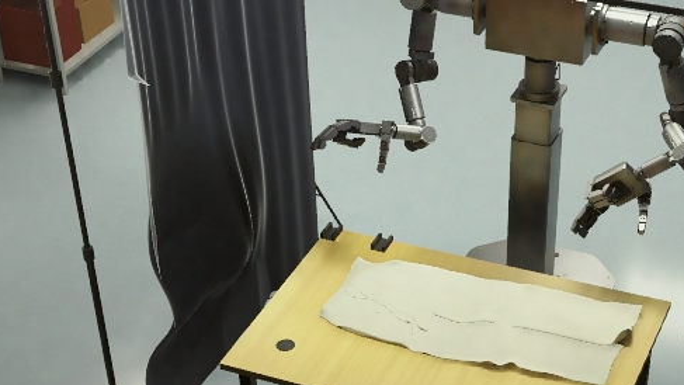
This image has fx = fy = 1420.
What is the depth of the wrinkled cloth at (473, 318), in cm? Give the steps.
True size ≈ 92.0 cm
Edge pixels: (335, 293), (623, 346)
Size in pixels = √((623 − 335)² + (346 − 293)²) = 293 px
Depth = focal length × true size ÷ size in pixels = 1420 × 92.0 ÷ 293 = 445.9 cm
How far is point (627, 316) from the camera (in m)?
4.414
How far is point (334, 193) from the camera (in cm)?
644.8
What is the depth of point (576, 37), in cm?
438.3
